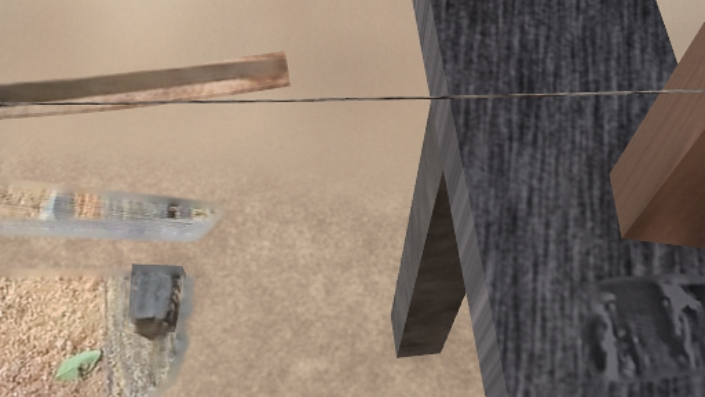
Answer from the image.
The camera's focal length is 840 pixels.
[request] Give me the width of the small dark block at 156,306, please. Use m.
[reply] Approximately 0.08 m.
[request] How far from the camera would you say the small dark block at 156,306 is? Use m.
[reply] Approximately 1.30 m.
